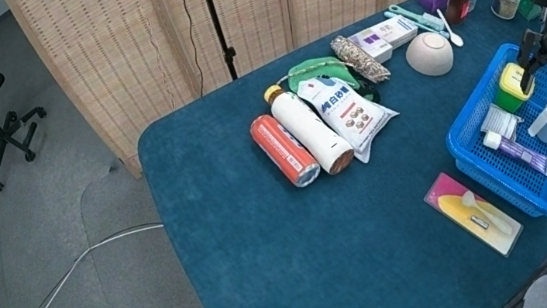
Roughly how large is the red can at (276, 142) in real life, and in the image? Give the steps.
Actual span ≈ 15.8 cm
Opposite edges: (254, 120), (313, 180)
Apparent span = sqrt((313 - 254)^2 + (180 - 120)^2) = 84 px
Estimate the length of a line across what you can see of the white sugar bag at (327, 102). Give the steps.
Actual span ≈ 18.3 cm
Opposite edges: (299, 83), (375, 134)
Apparent span = sqrt((375 - 299)^2 + (134 - 83)^2) = 92 px
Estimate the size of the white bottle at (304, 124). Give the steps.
Actual span ≈ 21.0 cm
Opposite edges: (272, 92), (346, 166)
Apparent span = sqrt((346 - 272)^2 + (166 - 92)^2) = 105 px
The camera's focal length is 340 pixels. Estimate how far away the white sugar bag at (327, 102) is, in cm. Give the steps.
Distance from the camera = focal length * actual span / apparent span = 340 * 18.3 / 92 = 67.6 cm
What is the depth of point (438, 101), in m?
0.71
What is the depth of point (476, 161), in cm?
50.6
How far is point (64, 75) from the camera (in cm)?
91.3
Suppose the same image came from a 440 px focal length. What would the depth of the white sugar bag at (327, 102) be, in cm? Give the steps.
Distance from the camera = focal length * actual span / apparent span = 440 * 18.3 / 92 = 87.5 cm
